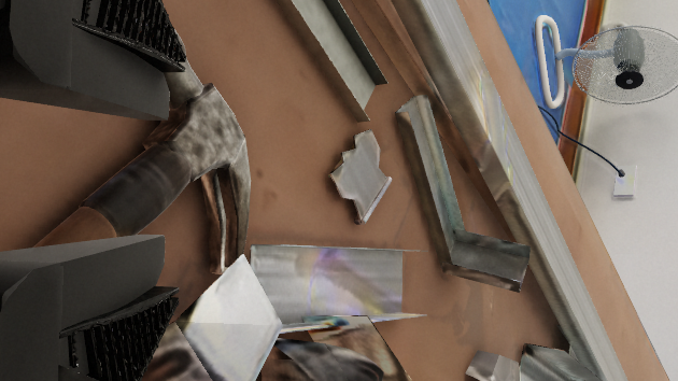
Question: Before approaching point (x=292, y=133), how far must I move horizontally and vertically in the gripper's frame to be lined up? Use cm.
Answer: 0.2 cm left; 2.6 cm up

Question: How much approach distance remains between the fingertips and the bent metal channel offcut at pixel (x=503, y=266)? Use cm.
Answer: 32.2 cm

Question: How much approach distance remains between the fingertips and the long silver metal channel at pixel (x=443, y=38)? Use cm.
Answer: 25.9 cm

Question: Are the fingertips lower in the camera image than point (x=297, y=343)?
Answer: no

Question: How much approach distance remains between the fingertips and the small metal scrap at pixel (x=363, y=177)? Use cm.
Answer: 22.1 cm

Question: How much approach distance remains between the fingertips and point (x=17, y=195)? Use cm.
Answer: 3.3 cm

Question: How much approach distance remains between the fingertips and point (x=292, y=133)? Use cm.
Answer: 17.2 cm

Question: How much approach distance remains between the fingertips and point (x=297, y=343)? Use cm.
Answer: 13.2 cm

